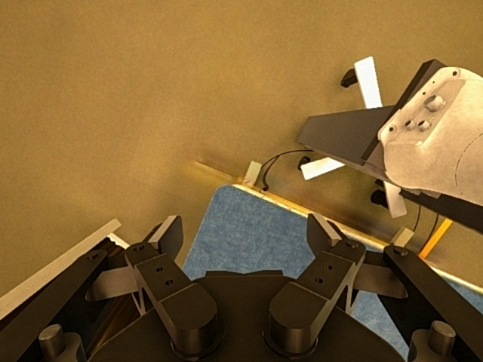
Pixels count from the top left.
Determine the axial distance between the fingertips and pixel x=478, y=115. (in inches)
7.2 in more.
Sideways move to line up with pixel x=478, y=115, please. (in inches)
From here, 13.1 in right.
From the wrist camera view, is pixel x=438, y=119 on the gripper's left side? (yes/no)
no
